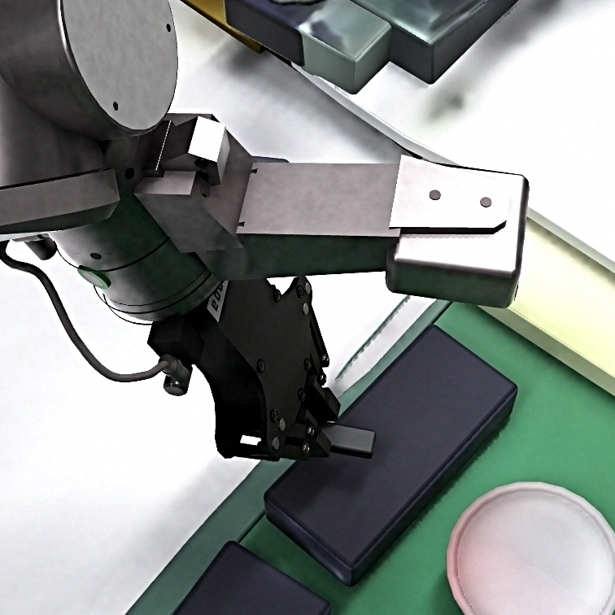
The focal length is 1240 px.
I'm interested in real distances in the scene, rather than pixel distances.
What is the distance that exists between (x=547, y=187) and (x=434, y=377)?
0.138 metres

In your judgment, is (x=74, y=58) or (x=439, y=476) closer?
(x=74, y=58)

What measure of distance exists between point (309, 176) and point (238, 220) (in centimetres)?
3.0

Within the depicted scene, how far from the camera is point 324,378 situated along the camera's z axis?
23.26 inches

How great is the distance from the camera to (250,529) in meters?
0.650

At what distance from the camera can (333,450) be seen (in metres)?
0.607

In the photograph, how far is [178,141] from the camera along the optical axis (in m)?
0.430

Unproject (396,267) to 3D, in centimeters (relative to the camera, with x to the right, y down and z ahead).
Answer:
(3.1, -1.4, 43.1)

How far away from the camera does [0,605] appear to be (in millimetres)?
629

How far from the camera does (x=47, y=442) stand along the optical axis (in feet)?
2.216

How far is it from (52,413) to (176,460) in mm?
75

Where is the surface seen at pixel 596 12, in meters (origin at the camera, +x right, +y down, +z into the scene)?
(0.182, -0.186, 0.784)

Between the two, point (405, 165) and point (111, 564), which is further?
point (111, 564)

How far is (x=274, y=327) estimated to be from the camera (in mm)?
540

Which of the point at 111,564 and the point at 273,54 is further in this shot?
the point at 273,54

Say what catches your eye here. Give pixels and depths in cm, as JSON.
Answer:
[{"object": "dark rectangular block", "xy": [460, 396], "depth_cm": 65.3}, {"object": "cup", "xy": [554, 582], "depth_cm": 59.2}]

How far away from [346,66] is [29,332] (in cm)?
24.0

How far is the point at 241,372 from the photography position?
52.3 cm
